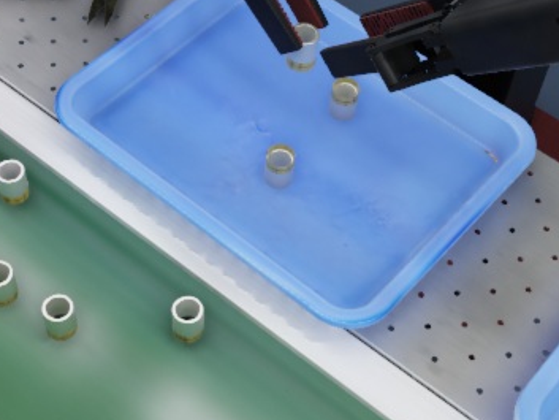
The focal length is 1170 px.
- line length the sleeve near (277, 173) to pixel (361, 338): 5.9 inches
- the sleeve near (277, 173) depth estimate: 36.8 inches
- depth reading for pixel (289, 208): 37.0 inches
- pixel (308, 352) range from camera: 34.1 inches
- pixel (391, 357) observed depth: 34.2 inches
- camera-to-pixel (361, 338) distance: 34.5 inches
- 3D distance between pixel (155, 181) and pixel (391, 357): 8.9 inches
- pixel (357, 238) depth estimate: 36.5 inches
